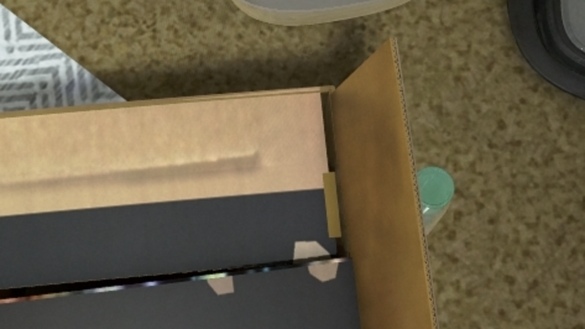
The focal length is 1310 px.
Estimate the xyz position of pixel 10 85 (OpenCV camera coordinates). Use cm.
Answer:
(-18.9, -5.3, 86.7)

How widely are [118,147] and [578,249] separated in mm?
376

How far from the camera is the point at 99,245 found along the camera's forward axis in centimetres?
60.1

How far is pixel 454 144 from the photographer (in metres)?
0.879

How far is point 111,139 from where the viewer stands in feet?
2.000

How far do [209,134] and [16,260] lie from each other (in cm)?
10.7

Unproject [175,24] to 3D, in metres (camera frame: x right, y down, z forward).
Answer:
(-0.080, -0.096, 0.888)

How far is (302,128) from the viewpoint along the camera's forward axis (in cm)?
61.7

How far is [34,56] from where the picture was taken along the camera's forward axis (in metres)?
0.873

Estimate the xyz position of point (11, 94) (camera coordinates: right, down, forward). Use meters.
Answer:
(-0.188, -0.047, 0.866)

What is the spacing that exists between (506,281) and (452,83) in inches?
5.41

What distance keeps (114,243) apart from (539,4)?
0.418 meters

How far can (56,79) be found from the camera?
2.855 ft

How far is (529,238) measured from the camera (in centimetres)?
86.6

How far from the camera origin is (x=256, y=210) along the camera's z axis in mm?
609

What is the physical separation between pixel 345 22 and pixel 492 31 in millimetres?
101

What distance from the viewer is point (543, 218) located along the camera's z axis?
2.853 ft
